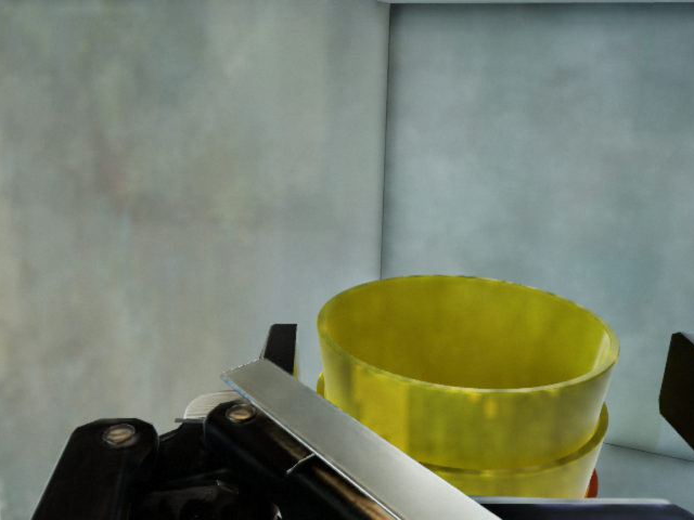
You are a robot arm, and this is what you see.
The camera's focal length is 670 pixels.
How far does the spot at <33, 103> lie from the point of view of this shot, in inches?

5.8 inches

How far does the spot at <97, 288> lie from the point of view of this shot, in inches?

6.8 inches

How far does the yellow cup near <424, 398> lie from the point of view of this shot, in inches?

5.7 inches

